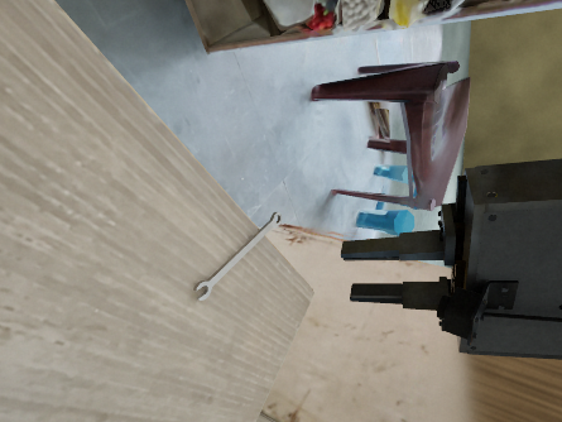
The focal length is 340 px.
Estimate the real-world distance between the surface at (11, 337) and the silver wrench @ (235, 255). Measure in cm. 17.0
Tell me how far into the scene the surface at (89, 340) sits, measured from the camera. Measure in cm. 23.4
Could you tell me how far apart the surface at (89, 340) and the surface at (282, 268) really are? Measure in cm. 21.0
The surface at (457, 211) and the silver wrench @ (235, 255): which of them is farther from the lens? silver wrench @ (235, 255)
closest to cam between the surface at (154, 119) and the surface at (424, 187)? surface at (154, 119)
Next: the surface at (282, 268) or the surface at (460, 90), which is closer to the camera? surface at (282, 268)
distance from camera to the surface at (11, 337)? Measure in cm. 20.0
Estimate the real-world distance between the surface at (457, 211) and the surface at (424, 187). Measure in cm. 83.1
